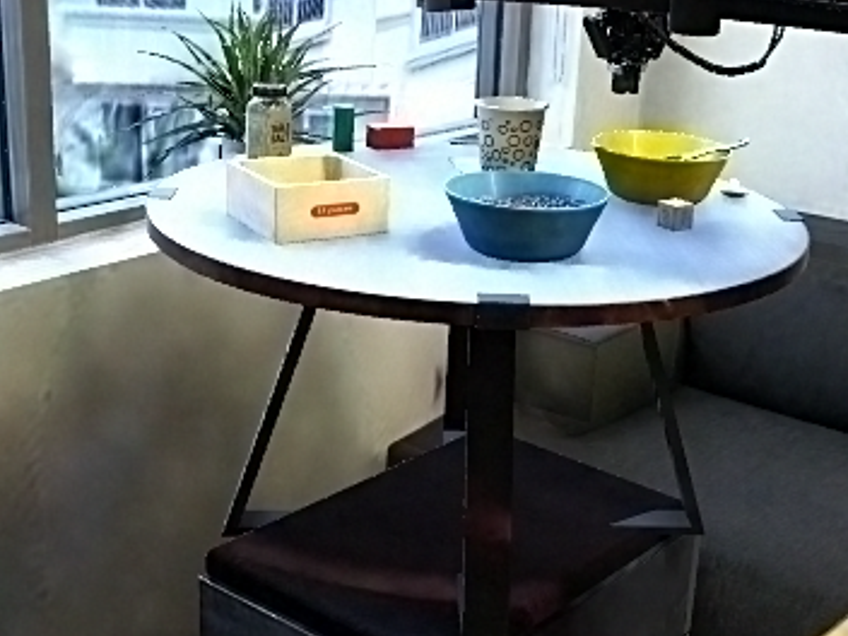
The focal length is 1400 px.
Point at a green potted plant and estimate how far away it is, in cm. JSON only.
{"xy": [251, 42], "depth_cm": 217.5}
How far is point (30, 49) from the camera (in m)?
1.977
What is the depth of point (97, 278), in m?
2.015
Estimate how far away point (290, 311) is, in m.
2.387
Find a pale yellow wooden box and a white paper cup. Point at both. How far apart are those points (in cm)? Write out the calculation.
Pale yellow wooden box: at (271, 193), depth ≈ 142.6 cm
White paper cup: at (511, 140), depth ≈ 165.6 cm
Difference across the image ≈ 24.9 cm
Depth difference = 165.6 - 142.6 = 23.0 cm
Distance = √(difference across the image² + depth difference²) = √(24.9² + 23.0²) = 33.9 cm
